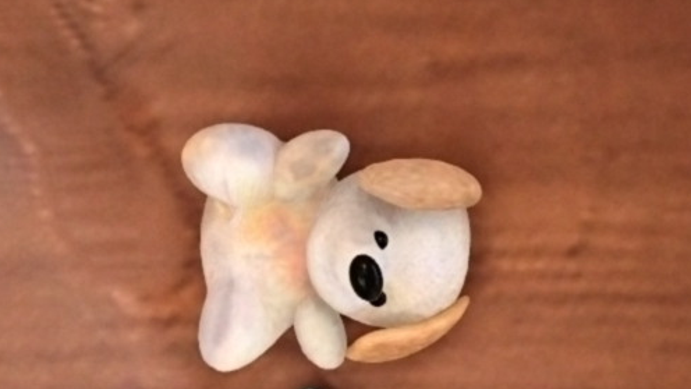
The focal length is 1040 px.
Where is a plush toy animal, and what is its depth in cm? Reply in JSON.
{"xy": [340, 253], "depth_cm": 20.4}
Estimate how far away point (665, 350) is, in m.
0.233
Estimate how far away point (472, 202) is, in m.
0.214
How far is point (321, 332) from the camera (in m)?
0.215
